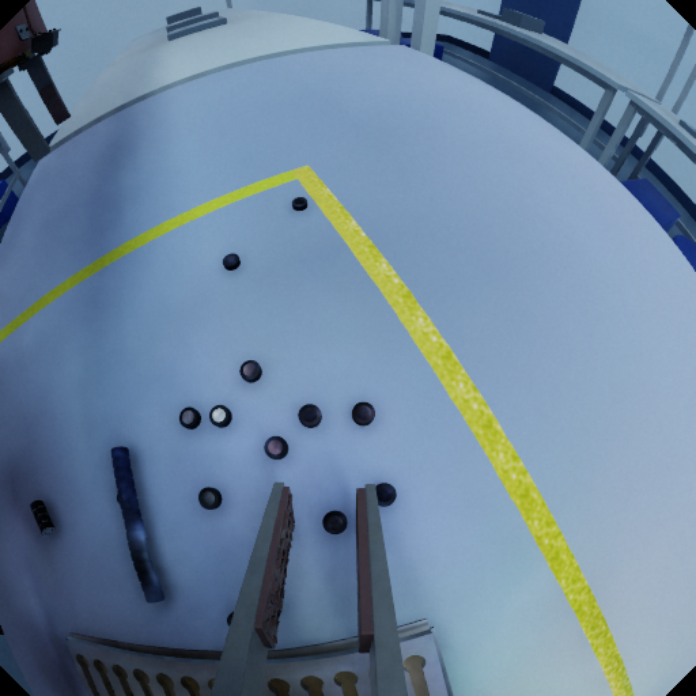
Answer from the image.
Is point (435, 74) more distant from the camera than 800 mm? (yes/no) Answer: no
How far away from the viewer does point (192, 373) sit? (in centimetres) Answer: Point (192, 373) sits about 16.0 cm away.
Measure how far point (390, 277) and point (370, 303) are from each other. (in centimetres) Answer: approx 2.2 cm
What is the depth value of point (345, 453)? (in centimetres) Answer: Estimated at 14.4 cm.
